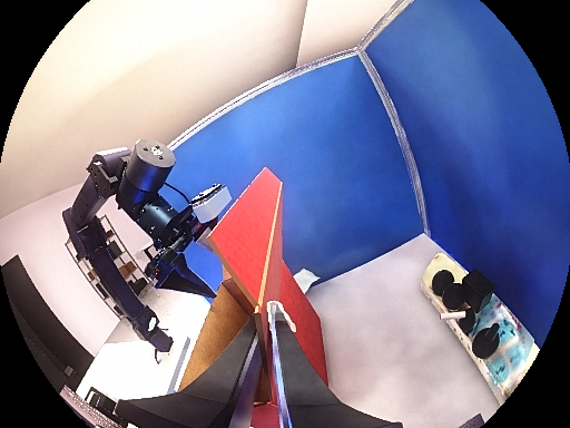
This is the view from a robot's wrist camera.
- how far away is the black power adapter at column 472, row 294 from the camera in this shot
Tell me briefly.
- It's about 163 millimetres away.
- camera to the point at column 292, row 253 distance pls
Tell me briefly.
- The point at column 292, row 253 sits about 421 millimetres away.
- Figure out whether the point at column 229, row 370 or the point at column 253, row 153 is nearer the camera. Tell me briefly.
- The point at column 229, row 370, I think.
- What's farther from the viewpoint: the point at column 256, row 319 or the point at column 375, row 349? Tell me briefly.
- The point at column 375, row 349 sits farther back.
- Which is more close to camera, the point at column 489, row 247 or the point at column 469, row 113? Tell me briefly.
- It's the point at column 469, row 113.
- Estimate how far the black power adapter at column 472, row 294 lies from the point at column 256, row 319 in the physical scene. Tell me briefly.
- I get 282 millimetres.
